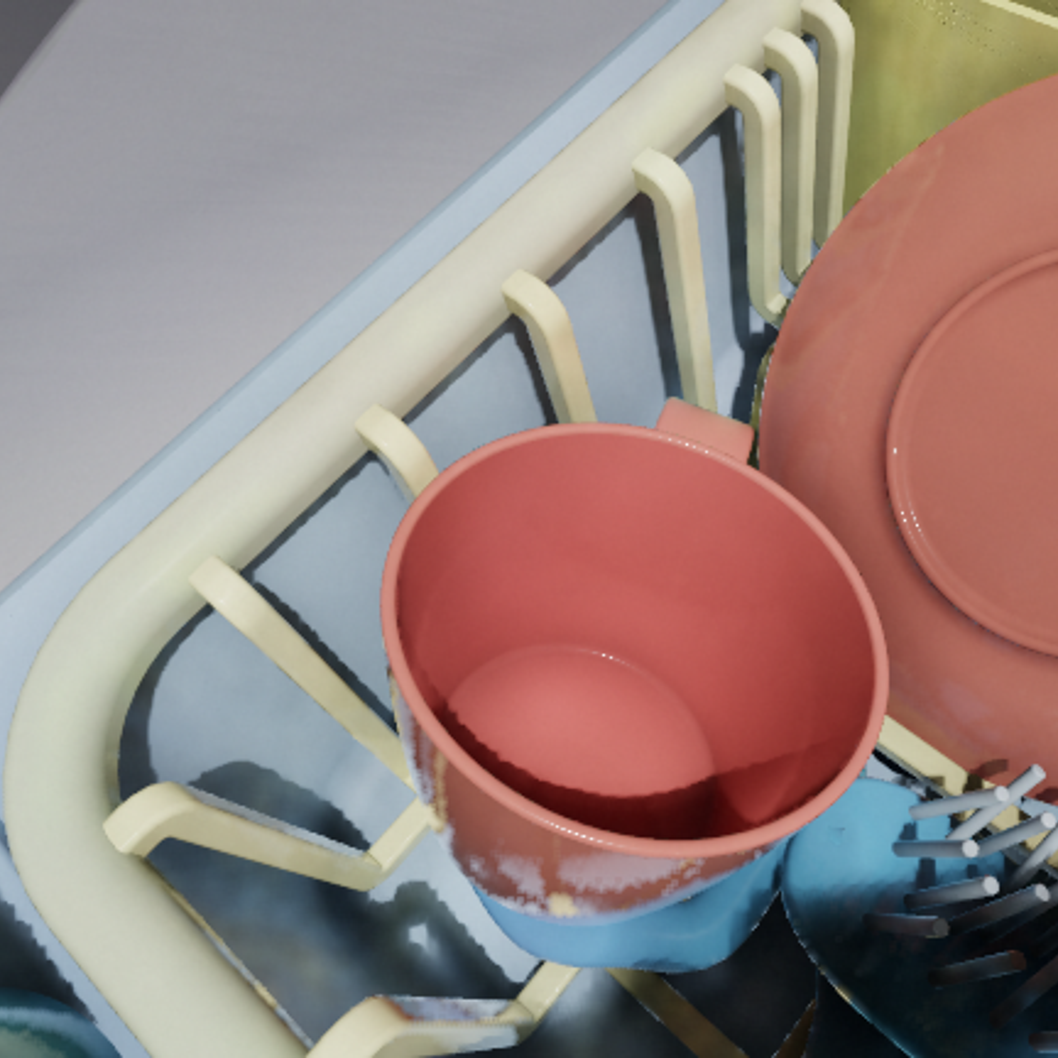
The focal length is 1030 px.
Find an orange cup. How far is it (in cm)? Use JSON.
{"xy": [576, 767], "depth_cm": 14.5}
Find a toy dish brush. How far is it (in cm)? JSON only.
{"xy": [873, 890], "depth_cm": 13.2}
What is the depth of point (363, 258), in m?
0.274
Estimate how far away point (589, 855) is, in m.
0.099
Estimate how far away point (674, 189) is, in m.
0.132
